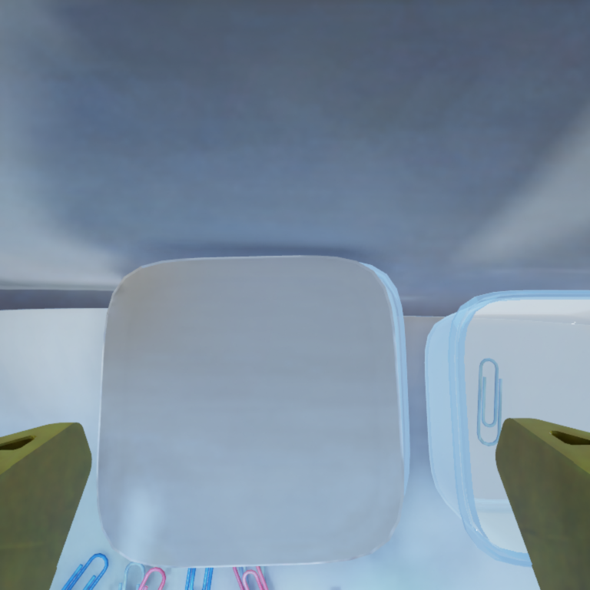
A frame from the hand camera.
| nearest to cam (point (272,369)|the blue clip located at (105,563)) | point (272,369) |
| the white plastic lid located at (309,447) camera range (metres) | 0.109 |
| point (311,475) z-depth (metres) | 0.108 |
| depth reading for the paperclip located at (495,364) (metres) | 0.154 |
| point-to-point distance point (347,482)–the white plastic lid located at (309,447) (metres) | 0.013 |
